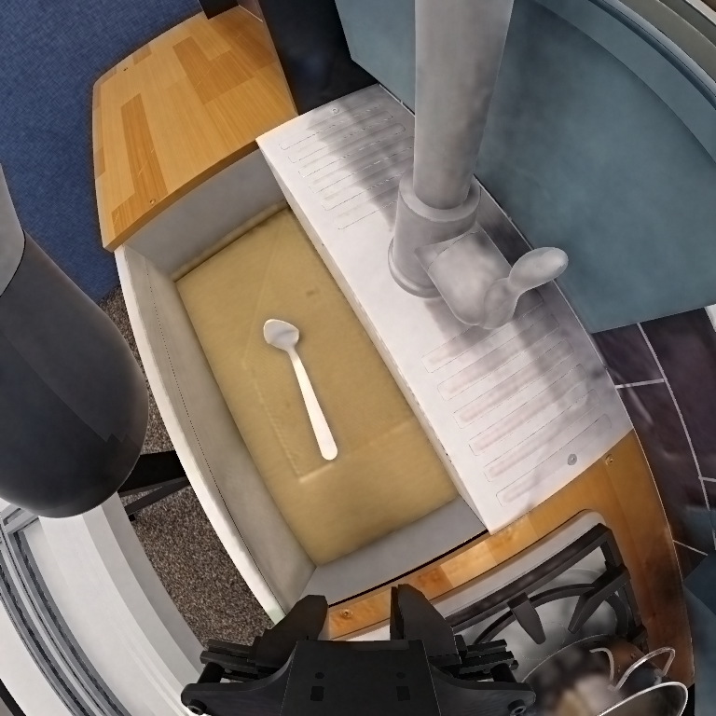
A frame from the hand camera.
**Question:** How far off is the tap lever at (488, 276) from point (444, 472) (inches)? Reply in plain English.
**Answer:** They're about 7.6 inches apart.

**Question:** Range to the tap lever at (488, 276) (inches)? Reply in plain English.
**Answer:** Its depth is about 5.3 inches.

**Question:** How much farther into the scene does point (148, 554) lie than point (444, 472) (inches)? Reply in plain English.
**Answer:** About 17.3 inches.

**Question:** Camera distance of the white spoon at (282, 338) (inches)? Reply in plain English.
**Answer:** It's 11.9 inches away.

